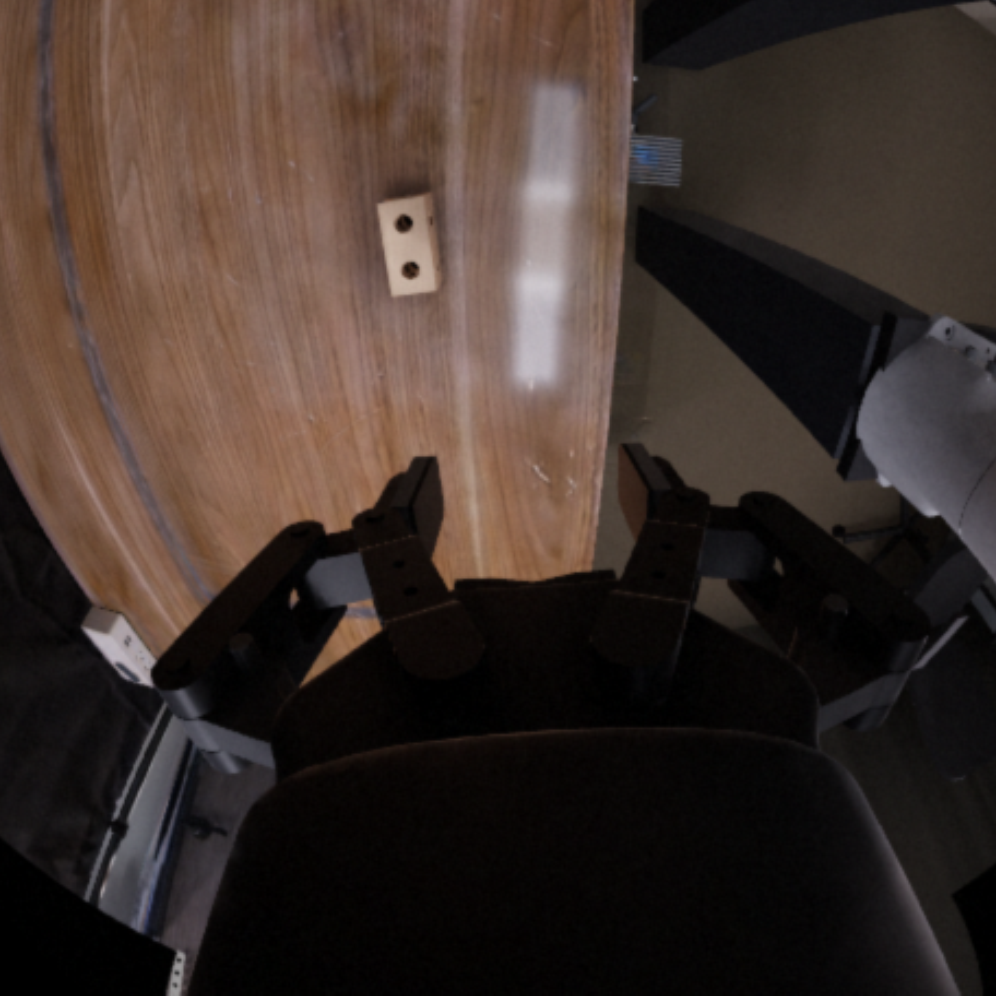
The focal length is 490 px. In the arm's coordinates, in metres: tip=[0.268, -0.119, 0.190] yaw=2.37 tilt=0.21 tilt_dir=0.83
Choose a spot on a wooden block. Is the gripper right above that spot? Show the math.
Wooden block: at (402, 243)
Going straight down, the gripper lands at: (516, 298)
Offset right in the picture ~ -0.066 m
Offset up in the picture ~ 0.051 m
Picture right, in the arm's axes = (cos(yaw), sin(yaw)) = (cos(2.37), sin(2.37)) = (-0.717, 0.697)
Picture up, in the arm's axes = (-sin(yaw), cos(yaw)) = (-0.697, -0.717)
Move = offset right * picture right + offset up * picture up = -0.066 * (-0.717, 0.697) + 0.051 * (-0.697, -0.717) = (0.012, -0.083) m
Target = tip + move = (0.268, -0.119) + (0.012, -0.083) = (0.280, -0.202) m
Distance to move = sqrt(0.012**2 + (-0.083)**2) = 0.084 m
Lined up (within 0.02 m)? 0.084 >= 0.02, so no
